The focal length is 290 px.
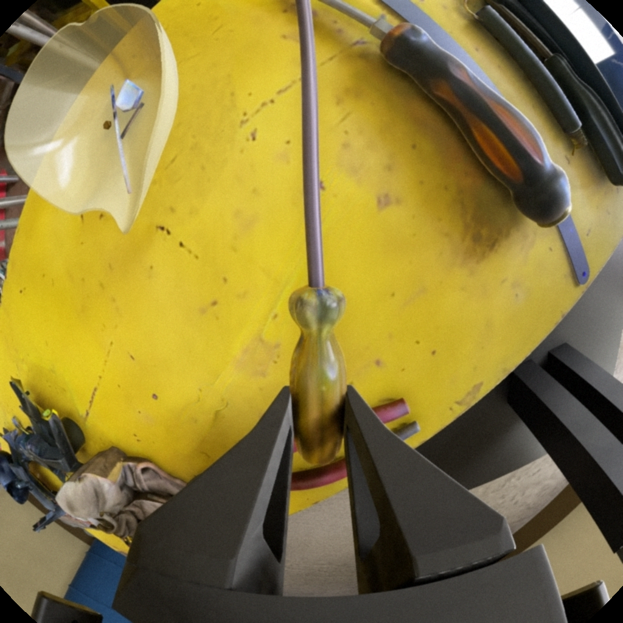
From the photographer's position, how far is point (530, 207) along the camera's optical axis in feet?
0.317

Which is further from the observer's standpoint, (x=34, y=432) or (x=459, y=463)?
(x=459, y=463)

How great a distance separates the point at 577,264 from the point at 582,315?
423 mm

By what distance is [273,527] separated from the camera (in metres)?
0.072

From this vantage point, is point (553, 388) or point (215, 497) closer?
point (215, 497)

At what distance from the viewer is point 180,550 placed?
0.029 m

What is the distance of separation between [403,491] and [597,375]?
502 millimetres

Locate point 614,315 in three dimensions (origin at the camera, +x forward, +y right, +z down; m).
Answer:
(0.364, 0.646, 0.008)

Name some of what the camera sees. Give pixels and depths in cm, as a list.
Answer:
- yellow handled screwdriver (311, 402): 8.9 cm

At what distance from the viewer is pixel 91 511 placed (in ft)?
0.454

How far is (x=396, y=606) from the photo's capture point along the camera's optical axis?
2.3 centimetres

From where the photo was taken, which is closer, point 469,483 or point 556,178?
point 556,178

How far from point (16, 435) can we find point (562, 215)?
53.6 centimetres

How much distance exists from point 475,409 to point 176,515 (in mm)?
528

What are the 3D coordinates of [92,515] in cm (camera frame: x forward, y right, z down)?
(13.9, -17.6, 16.4)

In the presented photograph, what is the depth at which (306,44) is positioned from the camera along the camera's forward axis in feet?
0.203

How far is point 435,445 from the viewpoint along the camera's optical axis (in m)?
0.463

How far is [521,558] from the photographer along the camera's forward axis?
2.4cm
